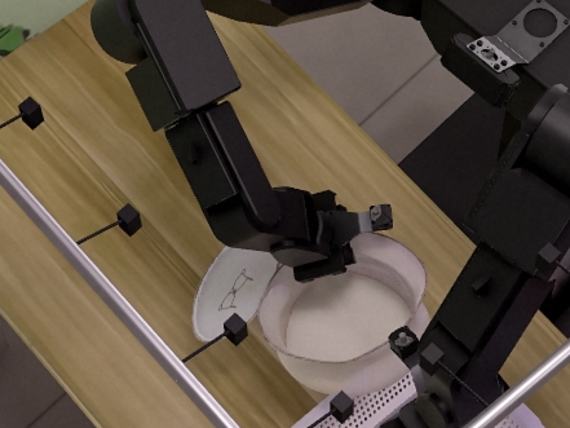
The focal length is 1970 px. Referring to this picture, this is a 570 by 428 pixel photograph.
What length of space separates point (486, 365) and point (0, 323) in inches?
59.10

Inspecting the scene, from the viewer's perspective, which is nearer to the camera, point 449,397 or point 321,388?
point 449,397

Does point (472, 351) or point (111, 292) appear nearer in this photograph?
point (111, 292)

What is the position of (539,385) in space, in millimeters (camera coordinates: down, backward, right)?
(139, -1603, 206)

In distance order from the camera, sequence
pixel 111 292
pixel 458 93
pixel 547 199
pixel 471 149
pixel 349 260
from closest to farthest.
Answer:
pixel 111 292, pixel 547 199, pixel 349 260, pixel 471 149, pixel 458 93

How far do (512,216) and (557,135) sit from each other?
0.095 metres

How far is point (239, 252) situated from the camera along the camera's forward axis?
2537 millimetres

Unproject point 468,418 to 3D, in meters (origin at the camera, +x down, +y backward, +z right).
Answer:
(0.212, -2.054, 0.191)

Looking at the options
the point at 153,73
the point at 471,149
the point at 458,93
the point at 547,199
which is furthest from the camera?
the point at 458,93

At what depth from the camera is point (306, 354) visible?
2470 millimetres

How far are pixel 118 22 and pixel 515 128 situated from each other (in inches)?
28.44

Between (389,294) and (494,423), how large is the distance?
920 millimetres

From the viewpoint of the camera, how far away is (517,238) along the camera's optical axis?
1.951 m

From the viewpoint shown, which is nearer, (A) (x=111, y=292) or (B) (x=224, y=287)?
(A) (x=111, y=292)

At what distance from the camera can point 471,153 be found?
10.847 ft

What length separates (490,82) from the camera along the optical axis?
2.225m

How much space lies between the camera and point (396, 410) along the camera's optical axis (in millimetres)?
2591

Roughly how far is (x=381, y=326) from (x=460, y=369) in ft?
1.619

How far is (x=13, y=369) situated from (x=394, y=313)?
1.116 meters

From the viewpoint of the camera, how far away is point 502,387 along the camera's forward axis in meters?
2.073

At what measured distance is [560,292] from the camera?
3.054 metres

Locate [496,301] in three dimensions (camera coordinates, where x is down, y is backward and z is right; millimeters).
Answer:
(88, -1973, 212)

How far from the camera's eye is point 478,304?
1.988 metres
